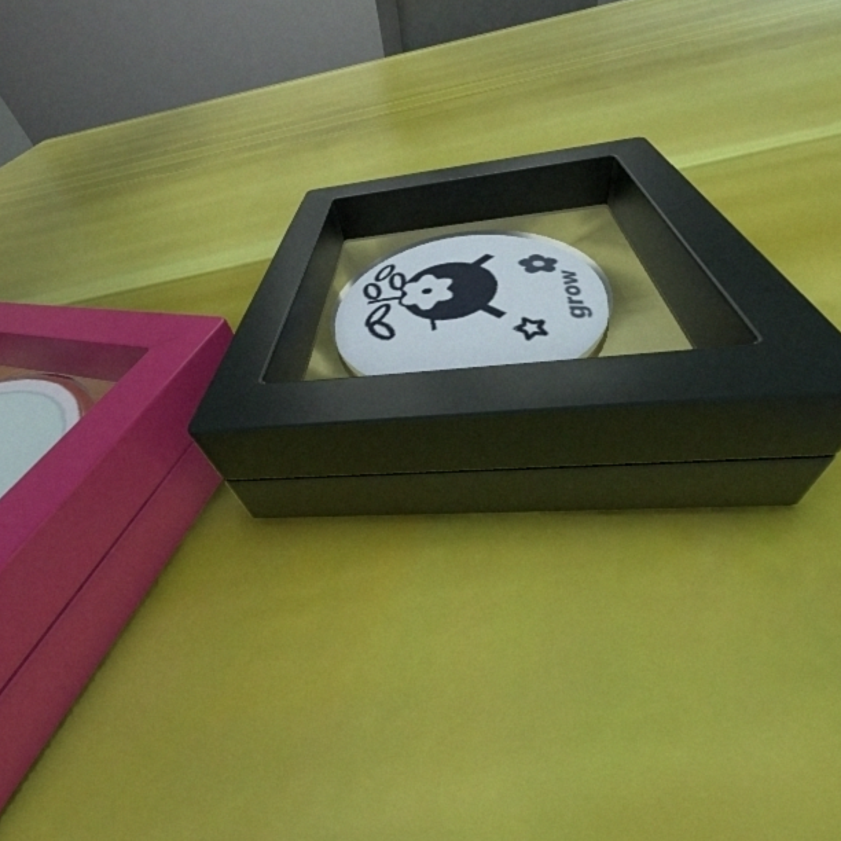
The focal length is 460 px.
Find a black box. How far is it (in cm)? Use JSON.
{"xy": [580, 411], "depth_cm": 4.3}
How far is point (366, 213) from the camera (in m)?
0.093
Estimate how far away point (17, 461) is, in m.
0.063
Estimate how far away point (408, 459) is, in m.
0.050
